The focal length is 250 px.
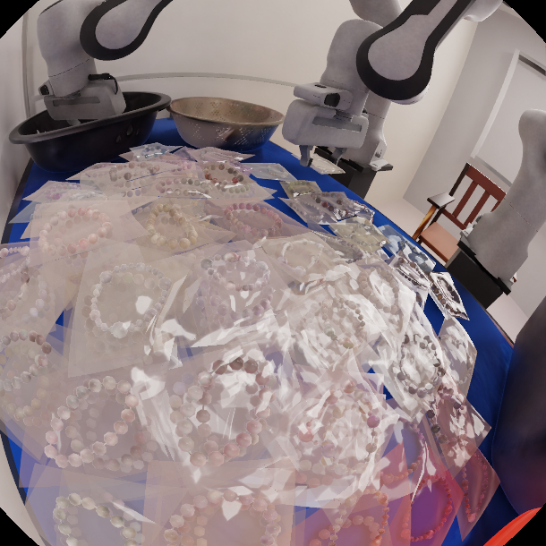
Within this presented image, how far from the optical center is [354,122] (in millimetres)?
389

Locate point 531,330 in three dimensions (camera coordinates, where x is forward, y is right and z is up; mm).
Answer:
(209, 374, -83)

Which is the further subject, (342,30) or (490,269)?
(490,269)

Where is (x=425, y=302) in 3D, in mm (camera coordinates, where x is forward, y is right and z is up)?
(282, 201, -38)

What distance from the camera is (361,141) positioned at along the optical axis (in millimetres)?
441

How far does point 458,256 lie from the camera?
43.4 cm

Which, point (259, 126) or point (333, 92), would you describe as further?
point (259, 126)

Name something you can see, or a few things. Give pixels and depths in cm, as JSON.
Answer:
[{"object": "bagged beige bead bracelet", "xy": [174, 219], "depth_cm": 19.5}, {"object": "bagged pink bead bracelet", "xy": [103, 226], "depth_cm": 15.4}]

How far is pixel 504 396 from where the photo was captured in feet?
0.601

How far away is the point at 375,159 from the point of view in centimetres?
60.8

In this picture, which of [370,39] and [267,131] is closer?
[370,39]

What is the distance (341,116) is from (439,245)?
1273 millimetres

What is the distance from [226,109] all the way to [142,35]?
368 mm

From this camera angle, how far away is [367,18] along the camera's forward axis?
0.296m

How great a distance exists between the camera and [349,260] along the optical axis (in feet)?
0.876

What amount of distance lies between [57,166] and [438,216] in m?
1.965

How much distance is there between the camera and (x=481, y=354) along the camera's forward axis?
23.9 centimetres

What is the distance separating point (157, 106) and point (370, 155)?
1.662 feet
